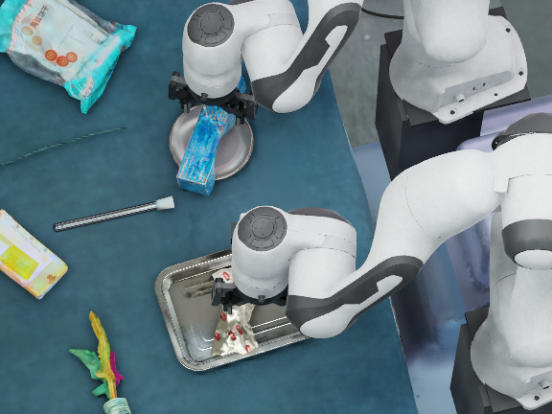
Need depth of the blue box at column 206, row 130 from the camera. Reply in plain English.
About 14.9 feet from the camera.
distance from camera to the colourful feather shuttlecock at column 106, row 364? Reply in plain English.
Its depth is about 14.5 feet.
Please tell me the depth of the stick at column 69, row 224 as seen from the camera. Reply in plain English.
It's 14.8 feet away.
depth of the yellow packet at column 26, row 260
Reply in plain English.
Maybe 14.7 feet.
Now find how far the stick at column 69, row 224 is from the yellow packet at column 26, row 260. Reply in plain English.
About 0.3 feet.
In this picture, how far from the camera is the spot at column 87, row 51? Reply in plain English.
The spot at column 87, row 51 sits about 15.1 feet away.
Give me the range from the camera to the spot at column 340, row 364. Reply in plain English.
Estimated at 14.6 feet.
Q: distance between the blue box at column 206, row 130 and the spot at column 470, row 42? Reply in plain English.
Around 1.7 feet.
